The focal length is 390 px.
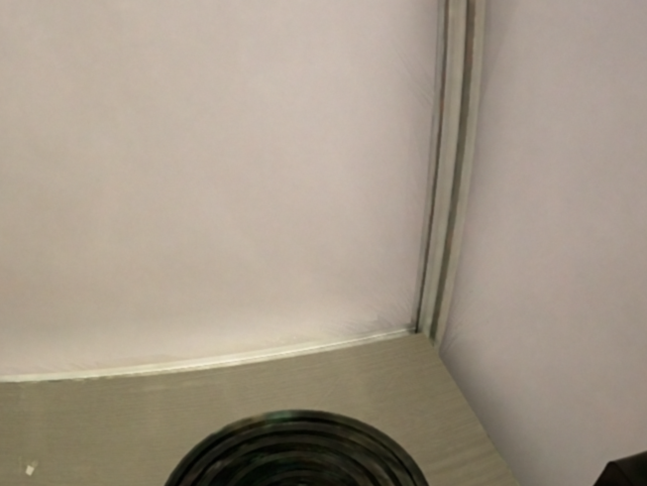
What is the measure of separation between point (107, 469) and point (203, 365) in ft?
0.487

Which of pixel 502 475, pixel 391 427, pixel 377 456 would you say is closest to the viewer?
pixel 377 456

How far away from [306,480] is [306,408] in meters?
0.209

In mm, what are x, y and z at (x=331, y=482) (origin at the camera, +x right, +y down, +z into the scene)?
(2, 76, 109)

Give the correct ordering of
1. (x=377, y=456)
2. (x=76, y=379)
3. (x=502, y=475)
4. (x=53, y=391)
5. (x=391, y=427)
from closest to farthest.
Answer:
(x=377, y=456) → (x=502, y=475) → (x=391, y=427) → (x=53, y=391) → (x=76, y=379)

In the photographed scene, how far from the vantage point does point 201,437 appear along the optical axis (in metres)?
0.284

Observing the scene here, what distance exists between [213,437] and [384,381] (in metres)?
0.245

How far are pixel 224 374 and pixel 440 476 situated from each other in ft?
0.691

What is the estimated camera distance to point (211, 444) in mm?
115

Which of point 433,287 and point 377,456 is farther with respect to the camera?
point 433,287

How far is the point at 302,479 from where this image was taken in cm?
11.3

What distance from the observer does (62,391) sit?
1.033 ft

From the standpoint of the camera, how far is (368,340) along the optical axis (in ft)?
1.343

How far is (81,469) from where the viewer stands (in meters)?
0.244

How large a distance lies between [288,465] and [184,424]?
0.221 meters

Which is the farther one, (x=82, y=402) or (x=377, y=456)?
(x=82, y=402)

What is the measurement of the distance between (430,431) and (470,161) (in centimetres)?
22.9

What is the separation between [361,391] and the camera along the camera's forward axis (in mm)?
327

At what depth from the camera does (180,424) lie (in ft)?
0.969

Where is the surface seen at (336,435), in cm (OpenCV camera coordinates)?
(0.4, 6.5, 12.2)

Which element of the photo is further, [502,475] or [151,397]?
[151,397]

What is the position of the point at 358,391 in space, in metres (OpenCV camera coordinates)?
(0.030, 0.130, 0.327)

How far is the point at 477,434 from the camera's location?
0.276 meters
